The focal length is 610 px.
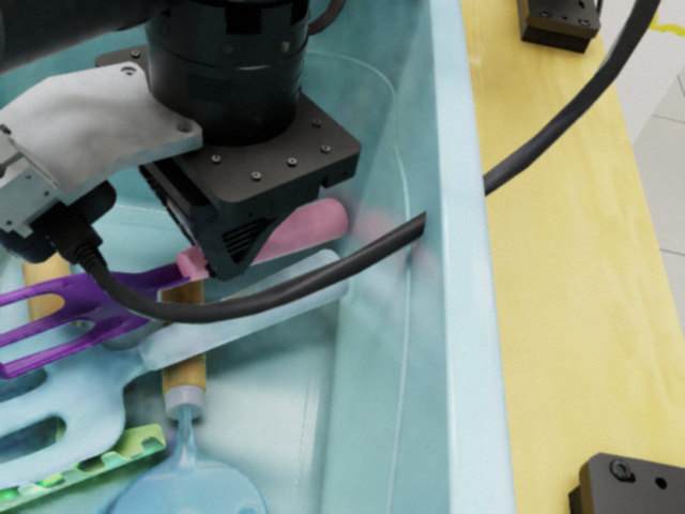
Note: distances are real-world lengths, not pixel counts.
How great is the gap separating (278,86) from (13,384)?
0.655ft

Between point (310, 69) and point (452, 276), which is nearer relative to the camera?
point (452, 276)

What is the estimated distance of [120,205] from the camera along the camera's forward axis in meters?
0.380

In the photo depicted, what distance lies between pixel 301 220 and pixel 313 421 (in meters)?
0.107

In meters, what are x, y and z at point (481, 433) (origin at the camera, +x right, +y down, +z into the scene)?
(0.029, 0.037, 0.127)

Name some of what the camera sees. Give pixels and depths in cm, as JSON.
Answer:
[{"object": "purple rake", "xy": [121, 320], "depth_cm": 25.2}]

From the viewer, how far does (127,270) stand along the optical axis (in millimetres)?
347

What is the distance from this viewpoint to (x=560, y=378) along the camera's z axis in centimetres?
34.9

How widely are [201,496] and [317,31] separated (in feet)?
0.644

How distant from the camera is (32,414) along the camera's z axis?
0.866 feet

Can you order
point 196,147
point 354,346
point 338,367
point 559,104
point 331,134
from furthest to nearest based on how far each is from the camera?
point 559,104 > point 338,367 > point 354,346 > point 331,134 > point 196,147

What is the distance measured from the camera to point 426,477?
5.30 inches

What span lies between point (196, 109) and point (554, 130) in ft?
0.395

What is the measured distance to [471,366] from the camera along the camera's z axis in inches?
5.40

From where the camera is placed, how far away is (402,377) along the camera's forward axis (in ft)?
0.567

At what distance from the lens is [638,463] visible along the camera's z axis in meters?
0.289

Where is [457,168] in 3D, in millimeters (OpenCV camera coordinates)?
(34, -26, 181)
